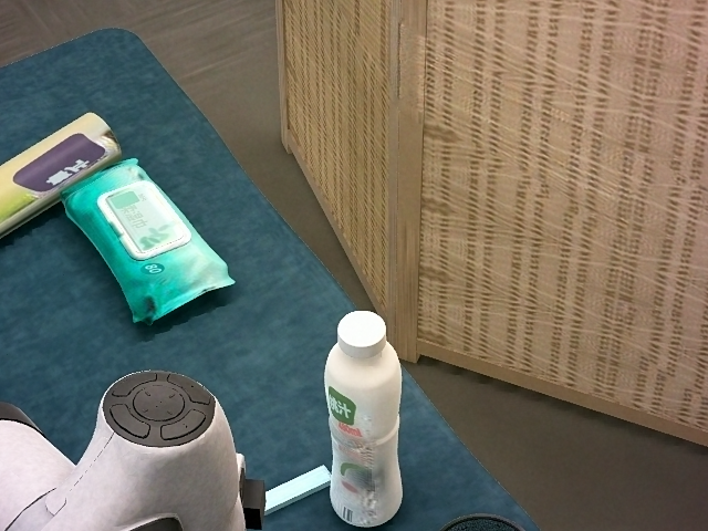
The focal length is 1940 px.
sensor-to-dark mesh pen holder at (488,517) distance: 1.6m
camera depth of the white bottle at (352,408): 1.6m
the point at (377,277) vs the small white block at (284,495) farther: the point at (377,277)
